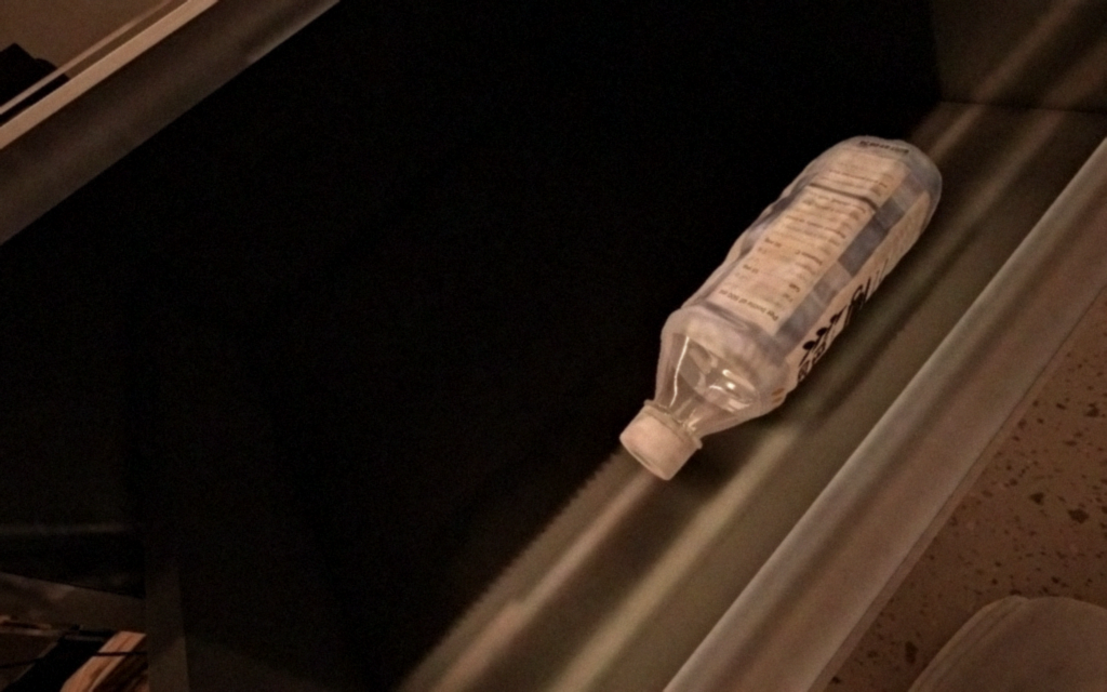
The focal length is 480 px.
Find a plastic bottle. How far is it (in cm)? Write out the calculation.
Pixel: (888, 188)
Opposite edges: (672, 420), (913, 145)
Size in the image = sqrt((913 - 672)^2 + (420 - 145)^2) = 366 px
Real size ≈ 17.3 cm
Distance = focal length * real size / size in the image = 480 * 17.3 / 366 = 22.7 cm
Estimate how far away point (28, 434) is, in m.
0.24
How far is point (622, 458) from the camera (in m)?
0.26
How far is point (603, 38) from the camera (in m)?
0.50
